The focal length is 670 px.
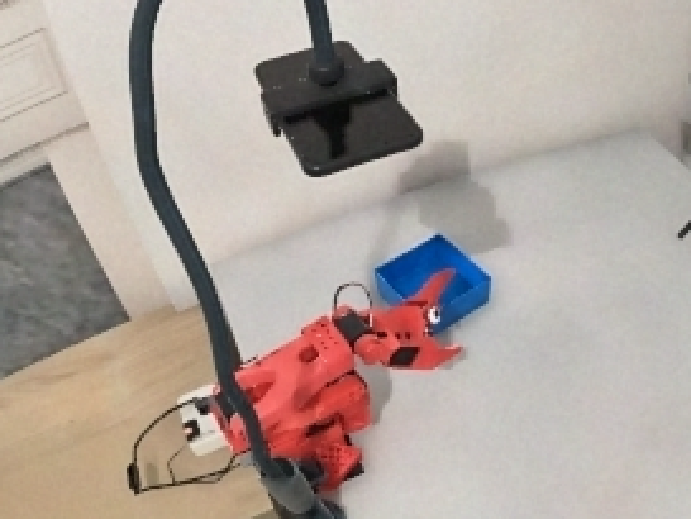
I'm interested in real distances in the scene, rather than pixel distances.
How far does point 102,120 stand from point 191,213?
194 millimetres

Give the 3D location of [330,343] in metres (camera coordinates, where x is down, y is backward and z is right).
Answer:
(0.076, -0.612, -0.014)

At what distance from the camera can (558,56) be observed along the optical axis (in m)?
0.95

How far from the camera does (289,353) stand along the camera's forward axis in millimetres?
622

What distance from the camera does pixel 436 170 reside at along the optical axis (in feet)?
3.36

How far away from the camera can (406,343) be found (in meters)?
0.63

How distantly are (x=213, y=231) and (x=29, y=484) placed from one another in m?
0.44

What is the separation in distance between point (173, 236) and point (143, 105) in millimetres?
79

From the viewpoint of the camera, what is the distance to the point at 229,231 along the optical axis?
960 millimetres

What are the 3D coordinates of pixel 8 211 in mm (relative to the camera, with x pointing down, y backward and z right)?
(-83, -889, -487)

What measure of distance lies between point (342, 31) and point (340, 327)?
401 mm

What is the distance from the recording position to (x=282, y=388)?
596 mm

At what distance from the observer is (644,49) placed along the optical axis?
3.234 feet

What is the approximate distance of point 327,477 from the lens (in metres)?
0.69

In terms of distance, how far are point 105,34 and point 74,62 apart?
0.154 feet

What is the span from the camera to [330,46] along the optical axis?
38.8 centimetres

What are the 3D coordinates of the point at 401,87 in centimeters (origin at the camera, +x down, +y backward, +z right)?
(-23.8, -90.3, 7.0)
